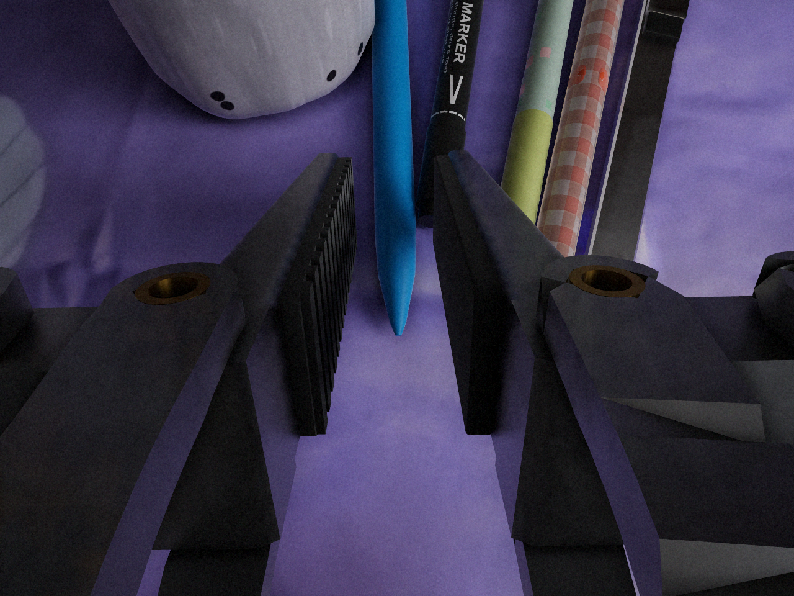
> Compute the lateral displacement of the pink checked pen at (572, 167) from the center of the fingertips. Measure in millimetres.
Looks like 44 millimetres to the right.
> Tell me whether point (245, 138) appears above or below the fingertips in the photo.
In the photo, point (245, 138) is above the fingertips.
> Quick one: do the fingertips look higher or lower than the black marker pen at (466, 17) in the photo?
In the photo, the fingertips appear lower than the black marker pen at (466, 17).
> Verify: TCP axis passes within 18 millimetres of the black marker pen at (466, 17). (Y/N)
N
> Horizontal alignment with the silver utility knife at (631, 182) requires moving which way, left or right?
Should be right.
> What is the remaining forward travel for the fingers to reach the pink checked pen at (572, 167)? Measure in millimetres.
17 millimetres forward.
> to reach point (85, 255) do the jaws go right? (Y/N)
N
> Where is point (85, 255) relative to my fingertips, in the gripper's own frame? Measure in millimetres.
The gripper should go 78 millimetres to the left, 17 millimetres down and 12 millimetres forward.
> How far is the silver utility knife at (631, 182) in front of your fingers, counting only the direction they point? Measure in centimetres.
Still 1.9 centimetres.
